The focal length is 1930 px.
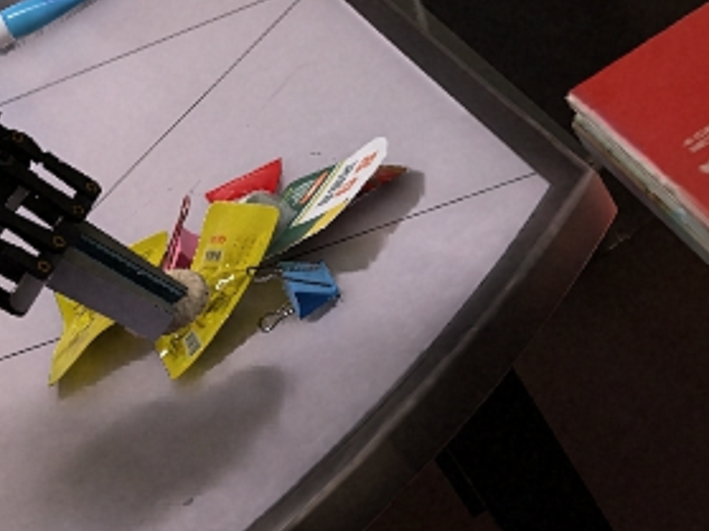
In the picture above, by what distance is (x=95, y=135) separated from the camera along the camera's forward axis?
4.695 feet

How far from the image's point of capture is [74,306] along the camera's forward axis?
121.0 centimetres

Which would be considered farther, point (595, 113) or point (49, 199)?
point (595, 113)

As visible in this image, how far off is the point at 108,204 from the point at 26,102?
26.3cm

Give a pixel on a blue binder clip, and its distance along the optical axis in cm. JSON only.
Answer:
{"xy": [318, 285], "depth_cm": 107.6}

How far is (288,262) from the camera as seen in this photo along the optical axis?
3.605 feet

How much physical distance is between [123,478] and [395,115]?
12.10 inches

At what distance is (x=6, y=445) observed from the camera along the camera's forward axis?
113.3cm

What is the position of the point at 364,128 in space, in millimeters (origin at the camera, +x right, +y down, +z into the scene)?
(7, -87, 1222)

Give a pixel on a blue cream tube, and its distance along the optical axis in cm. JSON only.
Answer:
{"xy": [44, 13], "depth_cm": 166.5}

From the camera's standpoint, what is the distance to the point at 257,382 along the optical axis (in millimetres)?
1048

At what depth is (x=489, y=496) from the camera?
1.218 metres

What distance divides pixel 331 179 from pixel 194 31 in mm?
379

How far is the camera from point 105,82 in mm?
1505

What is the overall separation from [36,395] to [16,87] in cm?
49.3

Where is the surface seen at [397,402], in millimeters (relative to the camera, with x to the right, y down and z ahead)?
(22, 68, 965)

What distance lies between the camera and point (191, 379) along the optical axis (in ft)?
3.560
